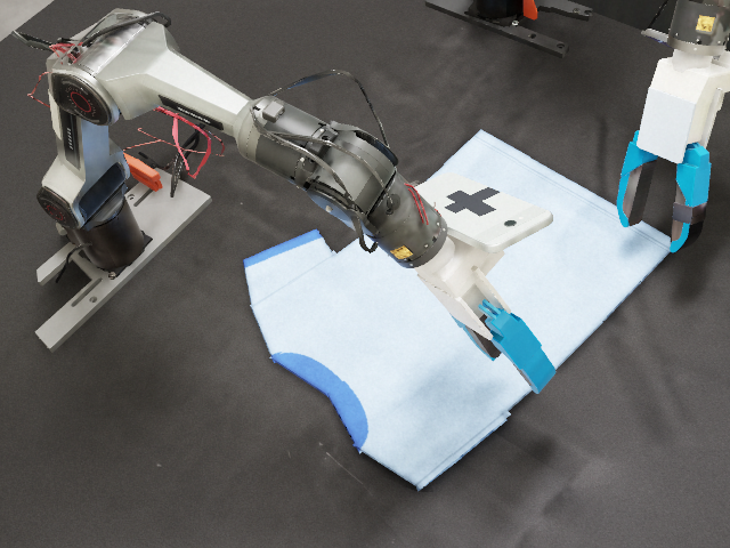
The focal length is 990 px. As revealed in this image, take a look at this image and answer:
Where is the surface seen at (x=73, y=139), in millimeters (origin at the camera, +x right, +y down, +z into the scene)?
(-299, -138, 1018)

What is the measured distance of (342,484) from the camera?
1036 millimetres

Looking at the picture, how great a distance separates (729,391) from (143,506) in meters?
0.628

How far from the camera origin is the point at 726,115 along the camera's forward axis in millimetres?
1261

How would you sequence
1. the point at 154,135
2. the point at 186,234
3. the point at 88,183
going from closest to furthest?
the point at 88,183
the point at 186,234
the point at 154,135

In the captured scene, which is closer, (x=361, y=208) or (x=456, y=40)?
(x=361, y=208)

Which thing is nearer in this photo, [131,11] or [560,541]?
[131,11]

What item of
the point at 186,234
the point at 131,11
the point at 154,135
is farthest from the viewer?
the point at 154,135

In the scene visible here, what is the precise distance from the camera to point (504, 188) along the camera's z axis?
123.1 centimetres

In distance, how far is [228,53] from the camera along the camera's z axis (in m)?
1.449

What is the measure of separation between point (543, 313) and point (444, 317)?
111 mm

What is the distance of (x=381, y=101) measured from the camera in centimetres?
135.3

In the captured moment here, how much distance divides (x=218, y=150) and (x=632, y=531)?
28.36 inches

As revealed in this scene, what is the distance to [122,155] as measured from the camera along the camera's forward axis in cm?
113.8

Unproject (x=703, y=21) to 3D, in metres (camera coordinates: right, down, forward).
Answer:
(0.329, -0.246, 0.971)

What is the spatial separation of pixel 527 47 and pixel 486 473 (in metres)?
0.636

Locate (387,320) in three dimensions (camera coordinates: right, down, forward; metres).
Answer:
(0.026, 0.053, 1.141)

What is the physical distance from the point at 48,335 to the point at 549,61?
747 millimetres

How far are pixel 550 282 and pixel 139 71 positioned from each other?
0.535 meters

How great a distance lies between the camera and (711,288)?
1118 millimetres

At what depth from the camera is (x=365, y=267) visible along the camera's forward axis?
1188mm

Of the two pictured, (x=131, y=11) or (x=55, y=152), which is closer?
(x=131, y=11)

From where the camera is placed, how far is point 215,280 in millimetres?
1211
